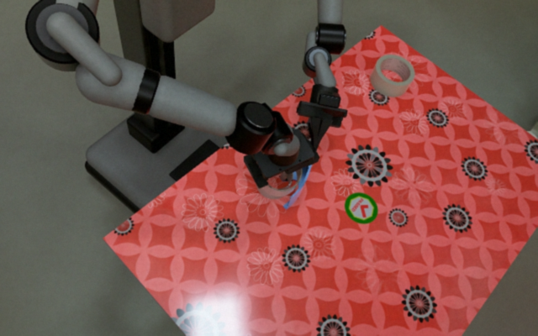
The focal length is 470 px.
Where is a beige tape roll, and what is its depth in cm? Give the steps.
Position in the image: (407, 74)
Endpoints: (382, 94), (401, 57)
Apparent span = √((401 − 382)² + (94 − 57)²) = 42 px
Physical span ≈ 11.1 cm
Distance from the camera = focal length × physical span ÷ apparent span = 470 × 11.1 ÷ 42 = 124.2 cm
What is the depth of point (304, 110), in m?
0.977
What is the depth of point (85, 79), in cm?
61.7
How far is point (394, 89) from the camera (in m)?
1.170
